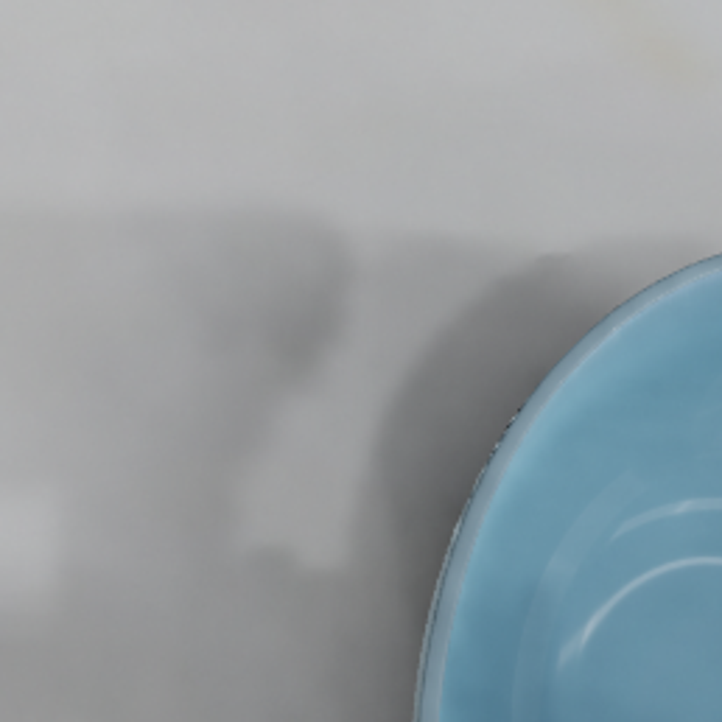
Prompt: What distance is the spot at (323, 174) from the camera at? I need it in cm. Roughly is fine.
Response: Roughly 22 cm.

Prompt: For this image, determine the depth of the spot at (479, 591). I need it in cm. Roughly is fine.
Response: Roughly 18 cm.

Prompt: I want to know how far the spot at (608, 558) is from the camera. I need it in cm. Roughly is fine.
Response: Roughly 20 cm.

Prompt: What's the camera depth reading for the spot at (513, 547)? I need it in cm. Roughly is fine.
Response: Roughly 19 cm.

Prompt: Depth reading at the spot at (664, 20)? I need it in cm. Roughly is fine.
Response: Roughly 25 cm.

